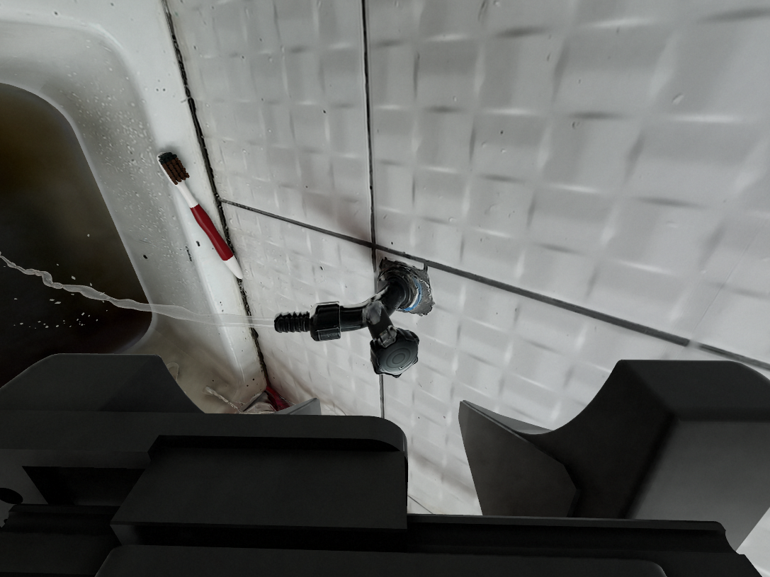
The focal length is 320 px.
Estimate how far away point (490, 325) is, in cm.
23.1
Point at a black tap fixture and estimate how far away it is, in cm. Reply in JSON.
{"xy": [389, 362], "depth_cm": 18.9}
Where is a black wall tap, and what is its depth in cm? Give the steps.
Pixel: (396, 292)
Opposite edges: (310, 332), (426, 274)
Apparent size = √((426 - 310)² + (332 - 274)²) = 130 px
Actual size ≈ 9.5 cm
Depth = focal length · actual size / apparent size = 320 · 9.5 / 130 = 23.4 cm
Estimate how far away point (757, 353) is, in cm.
15.1
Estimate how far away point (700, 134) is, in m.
0.13
